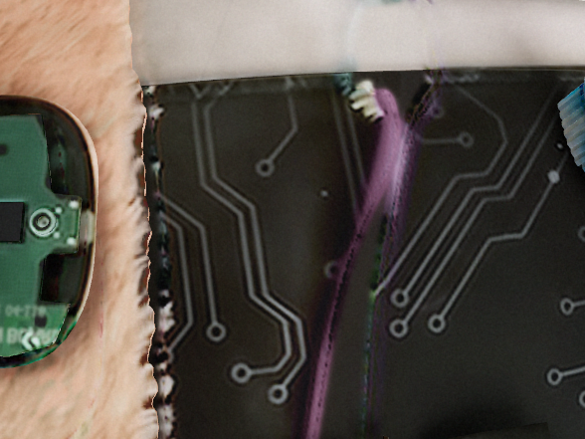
Operator: distance camera the surface at <319, 118>
Robot: About 13.8 centimetres from the camera.
Operator: Of the surface at <103, 9> and the surface at <66, 237>, which lies nearer to the camera?
Robot: The closer one is the surface at <66, 237>.
Operator: At what distance from the camera does the surface at <234, 120> appear?
Robot: Around 13.5 centimetres.
Operator: What is the distance between the camera and the surface at <150, 212>?
Robot: The camera is 12.7 centimetres from the surface at <150, 212>.
Operator: Depth reading at the surface at <430, 243>?
Robot: About 13.4 centimetres from the camera.
Operator: Please tell me the depth of the surface at <350, 301> as seen from the camera.
Robot: Somewhere near 12.8 centimetres.
